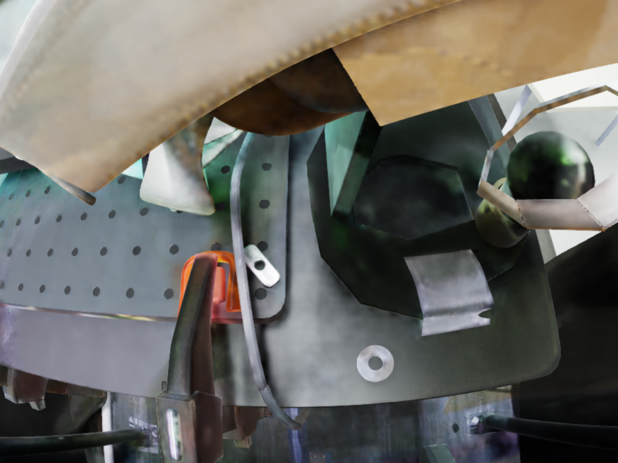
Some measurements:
- how far apart the point at 423,324 and the small metal plate at 267,276
Answer in inches.
- 3.3 inches
- Estimate the camera's range to the point at 423,324. Answer in inches.
- 6.5 inches
- Estimate how far from the lens the small metal plate at 267,276 is. Answer in inches.
- 6.6 inches
- Which object, the point at 104,433 or the metal washer at 377,352, has more distance to the camera?
- the point at 104,433
- Which is farther away in this picture, the point at 418,152 or the point at 482,413?
- the point at 482,413
- Estimate how far the metal washer at 377,352 lies from the point at 265,98 in the physical scene. Answer in inches.
- 5.3 inches
- In this photo, does the point at 265,98 lie less than 1 inch from the point the shot was taken from? Yes or no?
- no
- What's the depth to the point at 3,60 in inches?
- 4.7 inches
